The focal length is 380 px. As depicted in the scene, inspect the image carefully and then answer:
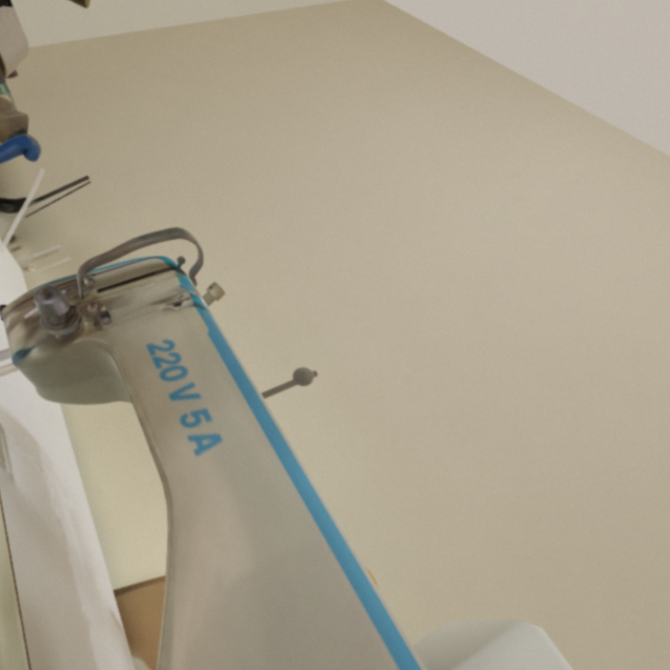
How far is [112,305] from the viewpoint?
25.9cm

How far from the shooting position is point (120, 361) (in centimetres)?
22.6

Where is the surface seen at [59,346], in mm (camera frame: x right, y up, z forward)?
(-184, -10, 229)

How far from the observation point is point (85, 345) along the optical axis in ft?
0.772

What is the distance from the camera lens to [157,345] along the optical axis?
0.237 metres

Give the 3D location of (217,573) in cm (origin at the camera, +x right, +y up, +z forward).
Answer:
(-5.5, -11.2, 15.0)

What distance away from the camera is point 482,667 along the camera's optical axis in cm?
14.3

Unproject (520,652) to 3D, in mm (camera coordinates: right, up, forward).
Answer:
(78, -137, 149)

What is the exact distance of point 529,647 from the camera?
151mm

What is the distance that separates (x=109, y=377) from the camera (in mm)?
262

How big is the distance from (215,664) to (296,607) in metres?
0.041

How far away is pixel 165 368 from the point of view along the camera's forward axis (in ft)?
0.739

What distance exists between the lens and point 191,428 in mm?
198
